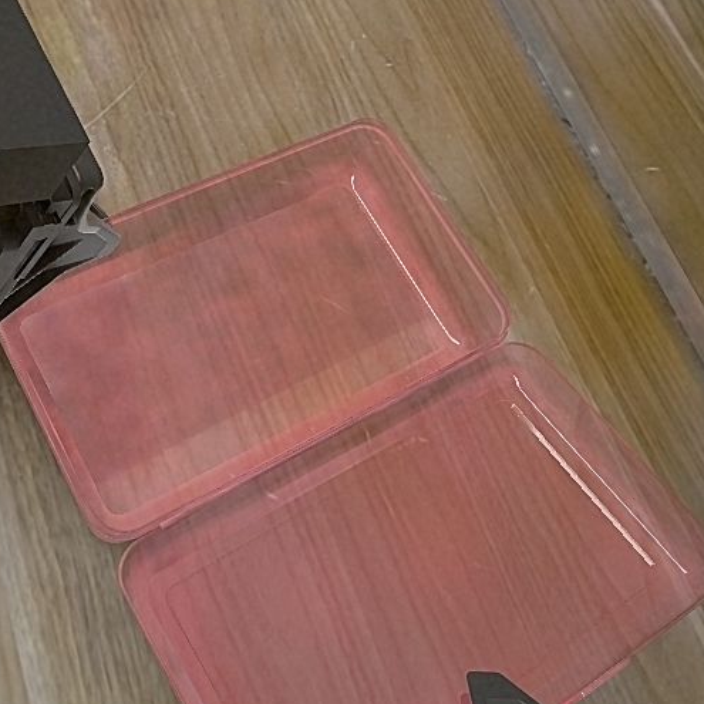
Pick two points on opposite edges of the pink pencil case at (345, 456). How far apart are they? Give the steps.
Actual size ~ 19.8 cm
Endpoints: (134, 615), (506, 335)
Size in the image = sqrt((506 - 134)**2 + (615 - 335)**2) = 466 px
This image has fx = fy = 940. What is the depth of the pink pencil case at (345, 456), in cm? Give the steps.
Depth = focal length * actual size / size in the image = 940 * 19.8 / 466 = 39.9 cm
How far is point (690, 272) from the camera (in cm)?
49.8
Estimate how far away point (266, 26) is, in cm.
51.6
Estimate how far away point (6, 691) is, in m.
0.35
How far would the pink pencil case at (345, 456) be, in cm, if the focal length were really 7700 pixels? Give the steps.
Depth = focal length * actual size / size in the image = 7700 * 19.8 / 466 = 327.2 cm
